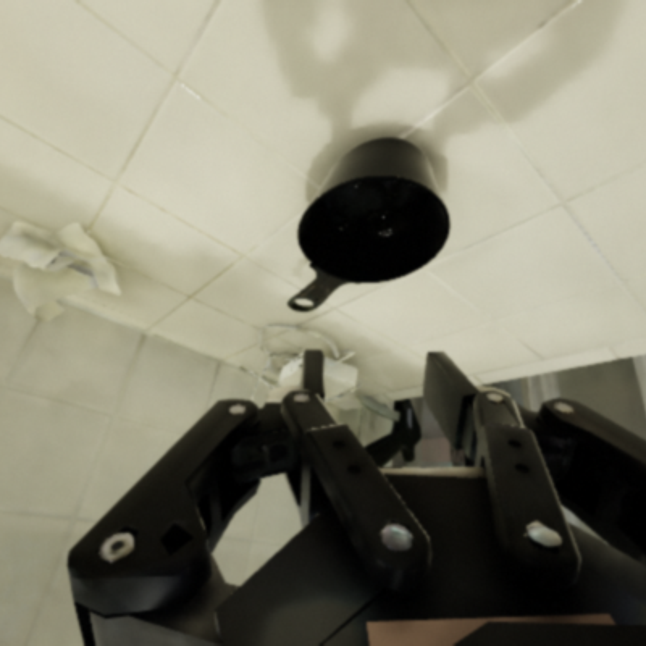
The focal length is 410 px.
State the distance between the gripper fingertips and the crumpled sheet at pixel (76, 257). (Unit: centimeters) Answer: 34.3 centimeters.
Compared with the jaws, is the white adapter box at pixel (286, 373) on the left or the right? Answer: Left.
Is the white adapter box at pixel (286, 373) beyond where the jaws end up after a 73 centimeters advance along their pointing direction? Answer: No.
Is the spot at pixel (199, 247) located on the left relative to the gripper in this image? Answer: Yes.
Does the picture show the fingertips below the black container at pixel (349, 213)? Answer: Yes.
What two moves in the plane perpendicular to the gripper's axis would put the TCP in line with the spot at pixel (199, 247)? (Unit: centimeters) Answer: Left by 12.0 centimeters, then up by 1.9 centimeters.
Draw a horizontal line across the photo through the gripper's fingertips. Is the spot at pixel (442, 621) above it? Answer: No.
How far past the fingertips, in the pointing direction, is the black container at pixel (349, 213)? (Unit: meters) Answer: 0.139 meters.
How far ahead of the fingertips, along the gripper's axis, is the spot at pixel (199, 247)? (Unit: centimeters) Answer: 21.1 centimeters.
